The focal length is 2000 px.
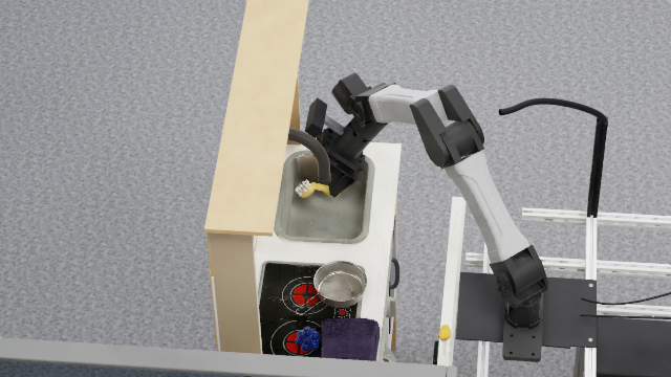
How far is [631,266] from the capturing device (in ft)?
12.51

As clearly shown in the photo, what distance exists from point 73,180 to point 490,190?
155.8 cm

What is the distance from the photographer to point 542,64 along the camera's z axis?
5093mm

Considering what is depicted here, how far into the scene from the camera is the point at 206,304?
4572mm

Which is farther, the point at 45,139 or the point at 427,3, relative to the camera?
the point at 427,3

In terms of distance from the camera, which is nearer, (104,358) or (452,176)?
(104,358)

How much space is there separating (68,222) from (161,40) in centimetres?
66.0

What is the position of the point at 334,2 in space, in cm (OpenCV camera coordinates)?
(-0.1, -49.1, 526.9)

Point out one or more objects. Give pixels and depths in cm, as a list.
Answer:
- yellow brush [314,186]: 398.2 cm
- blue grape bunch toy [310,334]: 364.6 cm
- pan [347,286]: 375.6 cm

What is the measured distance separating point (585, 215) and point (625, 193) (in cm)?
90.3

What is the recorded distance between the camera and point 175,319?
4542 millimetres

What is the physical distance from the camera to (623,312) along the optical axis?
373.2 cm

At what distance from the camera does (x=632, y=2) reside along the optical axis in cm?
524.7

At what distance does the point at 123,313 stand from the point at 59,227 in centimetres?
31.6

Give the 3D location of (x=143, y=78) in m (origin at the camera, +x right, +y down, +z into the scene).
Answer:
(-0.490, -0.281, 5.087)

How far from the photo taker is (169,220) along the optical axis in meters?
4.75

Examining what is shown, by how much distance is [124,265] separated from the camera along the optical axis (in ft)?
15.28

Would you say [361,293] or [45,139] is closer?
[361,293]
